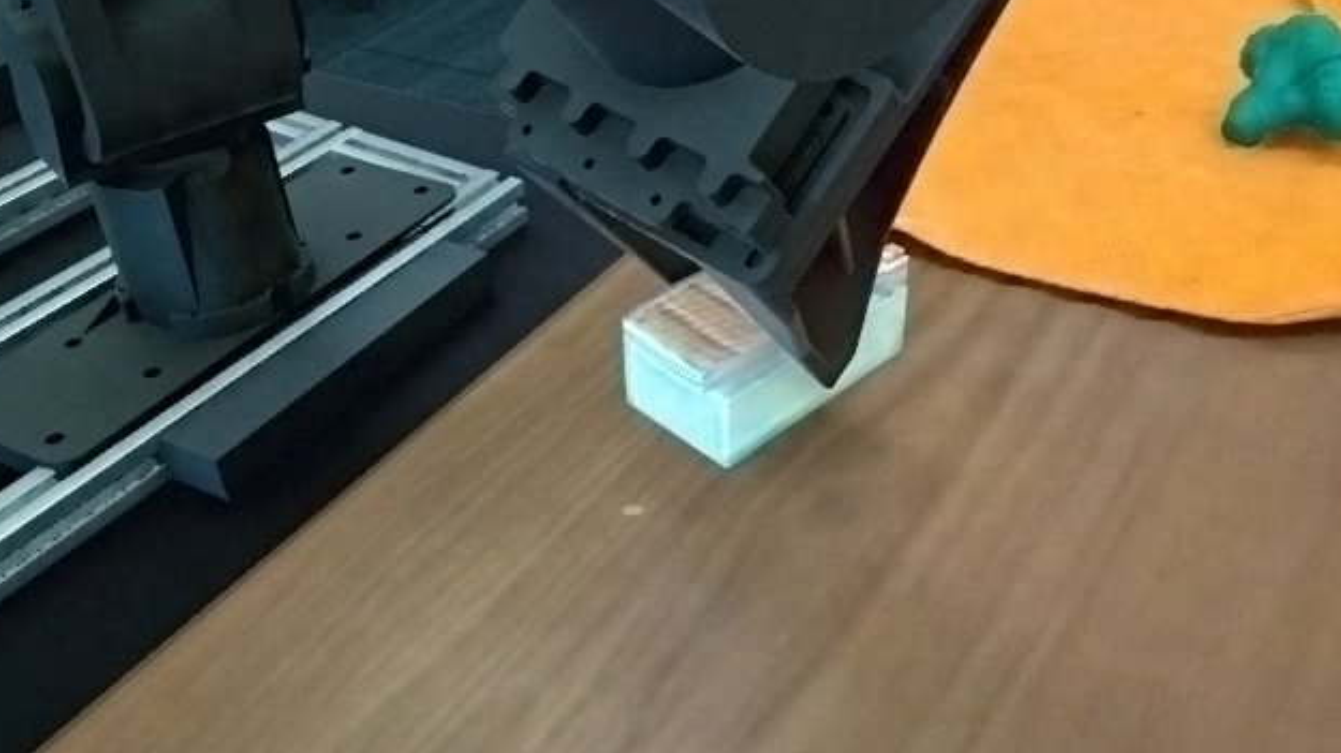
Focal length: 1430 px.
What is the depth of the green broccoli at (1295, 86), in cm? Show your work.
Actual span ≈ 3.8 cm
Edges: (1291, 17), (1298, 126)
Span in the image = √((1298 − 1291)² + (126 − 17)²) = 109 px
Distance = focal length × actual span / span in the image = 1430 × 3.8 / 109 = 49.9 cm
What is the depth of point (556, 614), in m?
0.34
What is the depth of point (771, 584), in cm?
34.9
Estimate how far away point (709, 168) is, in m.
0.27
